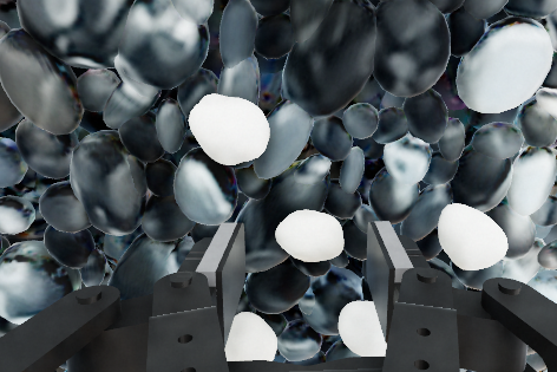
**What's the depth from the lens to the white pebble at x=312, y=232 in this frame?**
14.6 centimeters

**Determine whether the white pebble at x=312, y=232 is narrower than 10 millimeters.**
no

